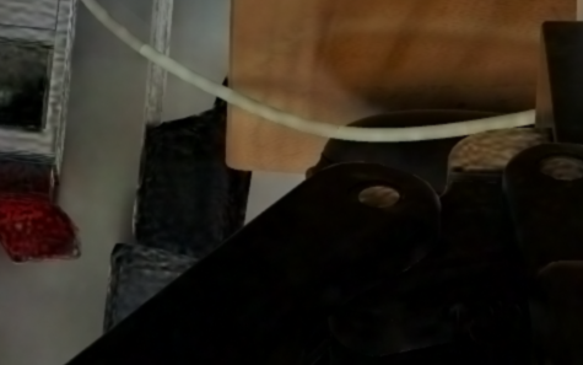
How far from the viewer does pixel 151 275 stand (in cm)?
211.0

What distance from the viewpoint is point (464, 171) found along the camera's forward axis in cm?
13.3

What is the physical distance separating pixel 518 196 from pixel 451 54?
0.684ft

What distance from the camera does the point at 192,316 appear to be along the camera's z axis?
10.4 centimetres

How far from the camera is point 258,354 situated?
10.2cm

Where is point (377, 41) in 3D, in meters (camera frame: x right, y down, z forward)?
(0.022, -0.036, 0.316)

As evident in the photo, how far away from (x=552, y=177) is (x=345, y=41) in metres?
0.200

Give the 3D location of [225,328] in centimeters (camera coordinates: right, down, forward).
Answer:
(-0.5, 1.2, 10.2)

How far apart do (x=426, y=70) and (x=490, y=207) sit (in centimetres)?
21.4

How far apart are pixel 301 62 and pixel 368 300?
222 millimetres

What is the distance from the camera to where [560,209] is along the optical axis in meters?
0.115

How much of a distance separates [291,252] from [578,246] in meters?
0.025

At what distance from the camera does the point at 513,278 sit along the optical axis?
0.121 meters

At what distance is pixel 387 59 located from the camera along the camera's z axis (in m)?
0.330

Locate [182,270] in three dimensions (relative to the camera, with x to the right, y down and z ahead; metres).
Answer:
(-0.184, 0.149, 2.133)

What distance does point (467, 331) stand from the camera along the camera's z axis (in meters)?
0.123

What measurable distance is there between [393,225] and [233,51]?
221 mm

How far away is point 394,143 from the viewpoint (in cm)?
34.8
